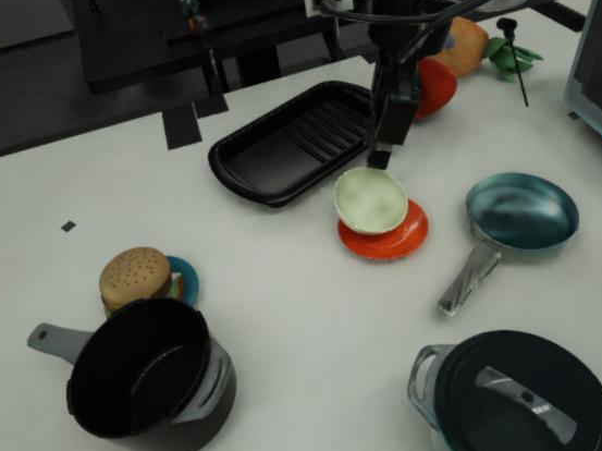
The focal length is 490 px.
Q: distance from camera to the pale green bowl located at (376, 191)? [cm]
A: 55.6 centimetres
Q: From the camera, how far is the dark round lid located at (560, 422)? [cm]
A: 30.4 centimetres
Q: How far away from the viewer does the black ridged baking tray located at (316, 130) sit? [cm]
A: 67.7 centimetres
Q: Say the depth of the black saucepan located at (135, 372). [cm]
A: 45.1 centimetres
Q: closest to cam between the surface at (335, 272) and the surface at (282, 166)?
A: the surface at (335, 272)
